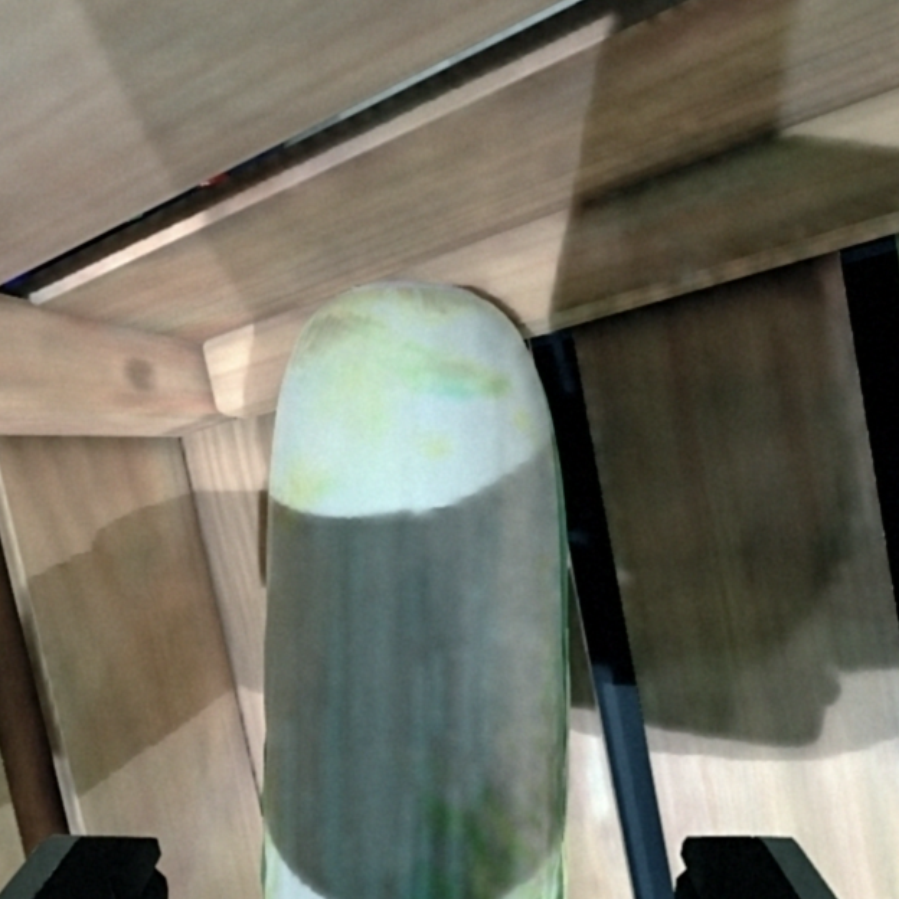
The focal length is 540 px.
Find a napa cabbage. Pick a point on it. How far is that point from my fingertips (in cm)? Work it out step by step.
Where the fingertips would meet: at (421, 857), depth ≈ 8.3 cm
Napa cabbage: at (441, 794), depth ≈ 10.2 cm
Forward = object depth − fingertip depth = 10.2 − 8.3 = 1.9 cm
Right of the fingertips ≈ 0.3 cm
Down from the fingertips ≈ 0.0 cm
Straight-line distance = √(forward² + right² + down²) = √(1.9² + 0.3² + 0.0²) = 1.9 cm
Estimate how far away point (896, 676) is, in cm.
13.1
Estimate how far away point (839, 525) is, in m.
0.131
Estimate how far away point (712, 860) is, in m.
0.073
